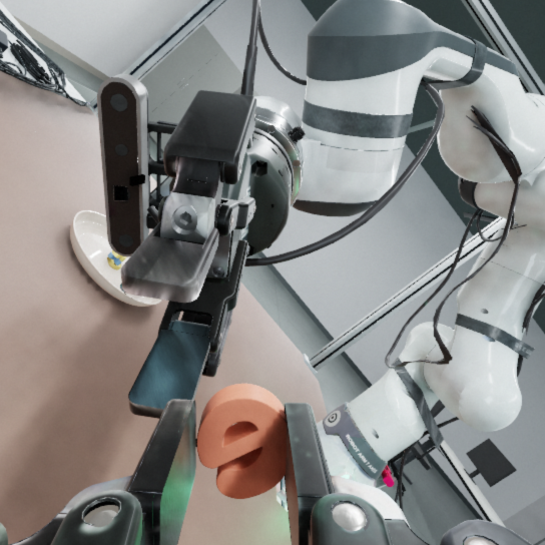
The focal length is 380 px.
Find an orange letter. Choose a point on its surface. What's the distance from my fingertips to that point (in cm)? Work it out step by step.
Where the fingertips would meet: pixel (243, 443), depth ≈ 10.3 cm
Orange letter: pixel (251, 453), depth ≈ 10.5 cm
Forward = object depth − fingertip depth = 10.5 − 10.3 = 0.2 cm
Right of the fingertips ≈ 0.2 cm
Down from the fingertips ≈ 0.4 cm
Straight-line distance = √(forward² + right² + down²) = √(0.2² + 0.2² + 0.4²) = 0.5 cm
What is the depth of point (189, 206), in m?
0.128
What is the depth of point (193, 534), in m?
0.405
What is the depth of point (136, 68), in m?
1.211
